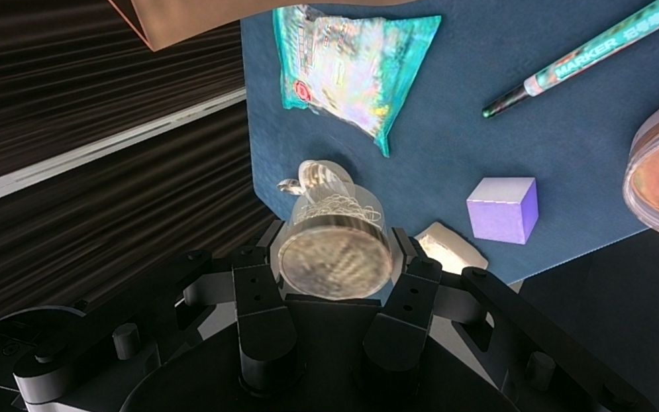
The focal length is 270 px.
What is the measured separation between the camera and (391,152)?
0.389 m

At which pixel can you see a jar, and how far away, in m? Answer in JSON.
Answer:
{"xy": [645, 134], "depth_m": 0.180}

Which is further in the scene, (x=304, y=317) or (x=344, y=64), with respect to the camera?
(x=344, y=64)

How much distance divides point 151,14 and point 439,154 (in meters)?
0.319

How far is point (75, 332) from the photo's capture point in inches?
2.67

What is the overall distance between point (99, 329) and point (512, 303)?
0.388 ft

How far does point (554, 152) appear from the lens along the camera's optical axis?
0.252 metres

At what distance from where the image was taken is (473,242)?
376 mm

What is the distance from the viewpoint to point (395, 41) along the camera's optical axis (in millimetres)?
279

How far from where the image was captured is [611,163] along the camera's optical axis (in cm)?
22.7

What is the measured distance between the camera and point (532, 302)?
50.1 cm

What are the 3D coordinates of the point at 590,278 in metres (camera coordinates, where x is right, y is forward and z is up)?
(0.435, 0.441, -0.120)

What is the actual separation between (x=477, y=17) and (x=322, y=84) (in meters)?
0.188

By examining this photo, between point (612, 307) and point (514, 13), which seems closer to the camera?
point (514, 13)

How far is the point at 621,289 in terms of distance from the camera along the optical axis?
0.446 metres

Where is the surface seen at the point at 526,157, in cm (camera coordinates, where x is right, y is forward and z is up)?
(20.1, 27.1, 4.9)

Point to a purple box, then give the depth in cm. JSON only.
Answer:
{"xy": [513, 222], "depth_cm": 26.4}

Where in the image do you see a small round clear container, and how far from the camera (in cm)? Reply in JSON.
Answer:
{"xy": [331, 199], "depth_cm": 13.9}

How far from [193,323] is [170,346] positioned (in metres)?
0.011

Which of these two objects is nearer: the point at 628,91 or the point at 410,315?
the point at 410,315
